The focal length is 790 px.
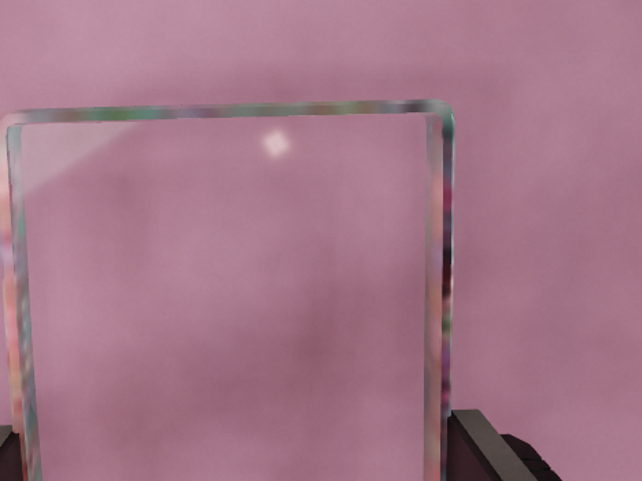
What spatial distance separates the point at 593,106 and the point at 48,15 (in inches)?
4.45

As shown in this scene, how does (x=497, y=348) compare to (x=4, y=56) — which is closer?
(x=4, y=56)

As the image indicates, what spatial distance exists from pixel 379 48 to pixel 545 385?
8.3cm

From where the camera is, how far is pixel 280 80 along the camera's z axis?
16.2 cm

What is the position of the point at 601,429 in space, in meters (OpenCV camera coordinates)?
(0.064, 0.043, 0.182)

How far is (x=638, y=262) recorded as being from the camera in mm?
177

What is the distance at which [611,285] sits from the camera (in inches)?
6.96

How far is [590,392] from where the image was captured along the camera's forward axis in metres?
0.180

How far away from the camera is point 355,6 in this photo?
0.161 m

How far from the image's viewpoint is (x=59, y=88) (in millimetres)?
157

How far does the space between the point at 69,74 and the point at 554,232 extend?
107mm

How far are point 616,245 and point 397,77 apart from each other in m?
0.061

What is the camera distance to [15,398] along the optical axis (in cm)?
13.2

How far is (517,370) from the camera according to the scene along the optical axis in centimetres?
17.8

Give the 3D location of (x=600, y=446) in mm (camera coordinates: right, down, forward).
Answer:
(64, 47, 183)

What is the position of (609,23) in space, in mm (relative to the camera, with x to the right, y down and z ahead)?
(59, -44, 168)

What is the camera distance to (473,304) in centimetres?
17.4

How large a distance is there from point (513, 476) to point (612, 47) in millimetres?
96

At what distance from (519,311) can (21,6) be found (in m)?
0.122
